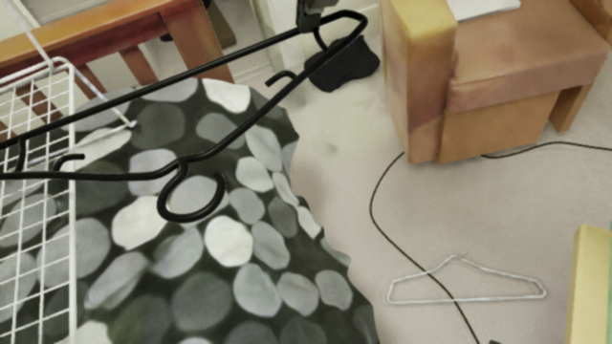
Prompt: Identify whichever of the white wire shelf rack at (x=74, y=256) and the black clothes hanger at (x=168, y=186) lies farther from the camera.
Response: The white wire shelf rack.

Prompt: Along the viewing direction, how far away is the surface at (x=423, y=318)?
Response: Approximately 1227mm.

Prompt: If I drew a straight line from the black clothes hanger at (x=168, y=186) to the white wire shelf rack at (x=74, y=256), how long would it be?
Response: Approximately 144mm.

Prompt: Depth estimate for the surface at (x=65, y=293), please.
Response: Approximately 566mm.

